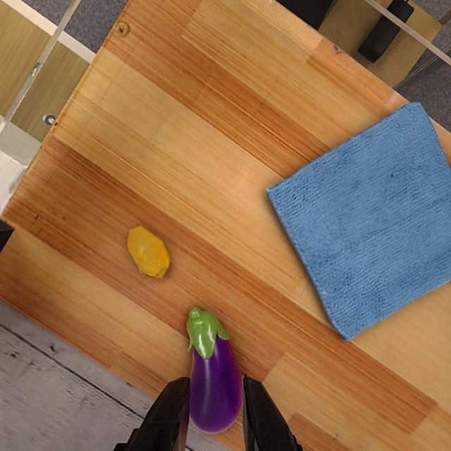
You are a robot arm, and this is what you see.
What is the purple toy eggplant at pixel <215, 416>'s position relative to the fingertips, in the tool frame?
right 0.0 cm, down 1.9 cm and forward 1.4 cm
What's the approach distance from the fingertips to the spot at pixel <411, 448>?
roughly 3.7 cm
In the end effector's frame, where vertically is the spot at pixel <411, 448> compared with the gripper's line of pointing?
down 5.6 cm
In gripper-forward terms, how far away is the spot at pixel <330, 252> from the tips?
roughly 0.7 cm
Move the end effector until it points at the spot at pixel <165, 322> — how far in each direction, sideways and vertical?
left 3.4 cm and up 3.2 cm
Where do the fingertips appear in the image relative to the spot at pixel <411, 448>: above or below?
above
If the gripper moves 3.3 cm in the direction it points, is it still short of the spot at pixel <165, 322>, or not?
nope
